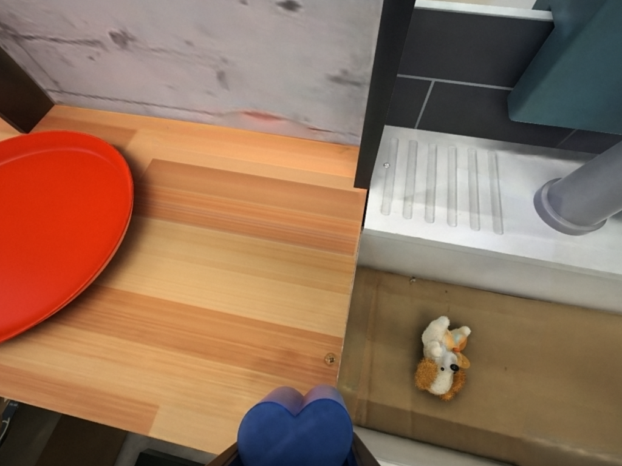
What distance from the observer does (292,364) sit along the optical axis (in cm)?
17.2

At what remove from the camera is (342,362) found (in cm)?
25.4

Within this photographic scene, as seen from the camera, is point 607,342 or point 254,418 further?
point 607,342

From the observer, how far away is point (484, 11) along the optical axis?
15.8 cm

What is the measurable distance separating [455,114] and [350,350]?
0.244 m

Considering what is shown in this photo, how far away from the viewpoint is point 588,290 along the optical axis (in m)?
0.224

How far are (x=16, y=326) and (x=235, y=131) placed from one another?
0.219 metres

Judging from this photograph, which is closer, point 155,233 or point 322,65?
point 322,65

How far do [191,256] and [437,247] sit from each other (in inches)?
7.97

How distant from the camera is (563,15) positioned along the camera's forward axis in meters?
0.141

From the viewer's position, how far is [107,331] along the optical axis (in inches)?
7.45

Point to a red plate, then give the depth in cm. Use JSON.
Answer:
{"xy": [53, 236], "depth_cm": 21.8}

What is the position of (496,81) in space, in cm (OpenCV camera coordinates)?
(14.5, -11.8, 19.1)

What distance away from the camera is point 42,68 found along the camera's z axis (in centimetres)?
25.3

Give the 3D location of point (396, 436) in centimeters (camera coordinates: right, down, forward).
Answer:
(7.5, 17.5, 22.1)

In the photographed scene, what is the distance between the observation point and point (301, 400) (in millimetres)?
108

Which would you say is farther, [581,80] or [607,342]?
[607,342]

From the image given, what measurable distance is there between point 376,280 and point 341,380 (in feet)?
0.358
